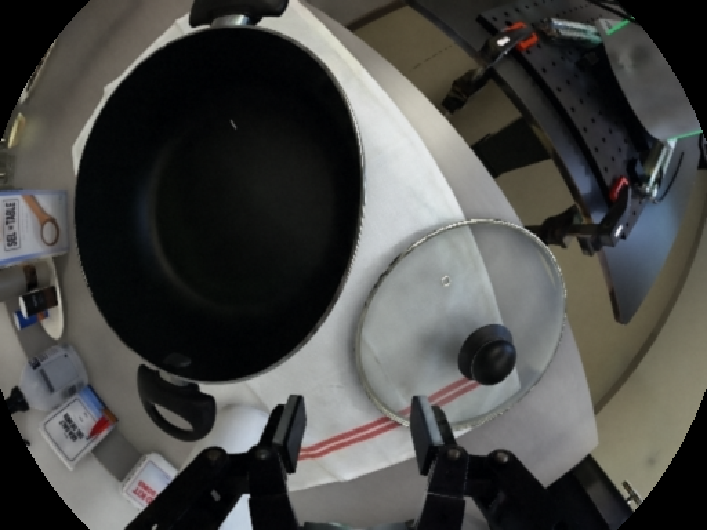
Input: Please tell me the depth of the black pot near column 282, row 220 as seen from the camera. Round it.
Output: 22 cm
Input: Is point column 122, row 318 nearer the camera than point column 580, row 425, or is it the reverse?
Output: Point column 122, row 318
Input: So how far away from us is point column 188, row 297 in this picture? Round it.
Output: 23 cm
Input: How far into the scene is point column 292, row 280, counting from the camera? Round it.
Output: 23 cm
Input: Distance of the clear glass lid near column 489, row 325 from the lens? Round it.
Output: 20 cm
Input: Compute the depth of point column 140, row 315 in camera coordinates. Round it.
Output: 17 cm
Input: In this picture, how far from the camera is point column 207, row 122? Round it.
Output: 20 cm
